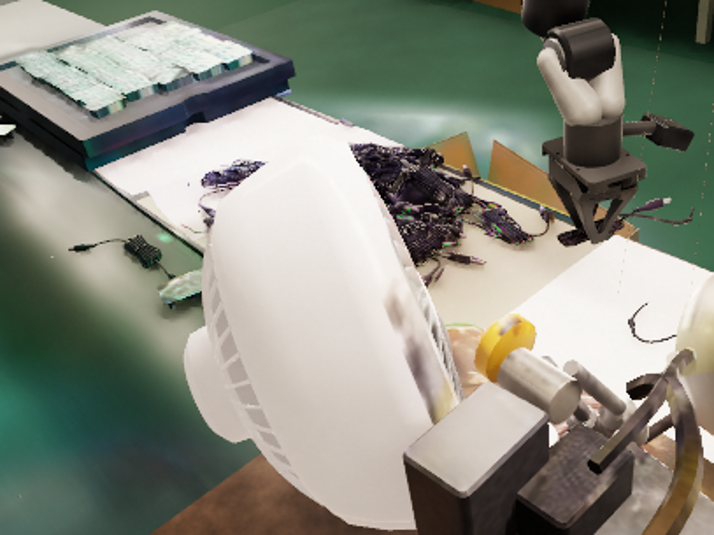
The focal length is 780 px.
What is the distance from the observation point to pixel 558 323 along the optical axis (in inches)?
32.12

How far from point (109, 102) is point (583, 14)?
899 millimetres

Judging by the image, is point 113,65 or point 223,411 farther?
point 113,65

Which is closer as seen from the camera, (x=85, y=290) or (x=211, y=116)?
(x=85, y=290)

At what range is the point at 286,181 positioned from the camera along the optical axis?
450mm

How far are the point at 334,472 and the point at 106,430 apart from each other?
0.469 metres

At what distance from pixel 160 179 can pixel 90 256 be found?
0.195m

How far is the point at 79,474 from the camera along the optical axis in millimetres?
775

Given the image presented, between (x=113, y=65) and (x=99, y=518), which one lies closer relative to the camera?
(x=99, y=518)

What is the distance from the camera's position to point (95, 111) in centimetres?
136.4

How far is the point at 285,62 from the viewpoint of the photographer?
4.701 ft

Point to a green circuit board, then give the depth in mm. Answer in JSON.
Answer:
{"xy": [183, 292], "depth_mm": 969}

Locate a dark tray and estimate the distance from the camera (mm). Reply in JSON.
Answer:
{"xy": [179, 128], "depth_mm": 1386}

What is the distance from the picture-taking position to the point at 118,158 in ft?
4.399

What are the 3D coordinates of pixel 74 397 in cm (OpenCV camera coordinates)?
(-30.5, 14.1, 87.2)

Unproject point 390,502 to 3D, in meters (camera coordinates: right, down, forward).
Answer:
(0.019, 0.128, 0.422)

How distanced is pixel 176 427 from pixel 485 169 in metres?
2.006

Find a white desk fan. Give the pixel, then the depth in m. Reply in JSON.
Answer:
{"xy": [300, 323], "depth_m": 0.410}

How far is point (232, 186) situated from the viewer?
47.07 inches

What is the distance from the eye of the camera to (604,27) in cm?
72.5
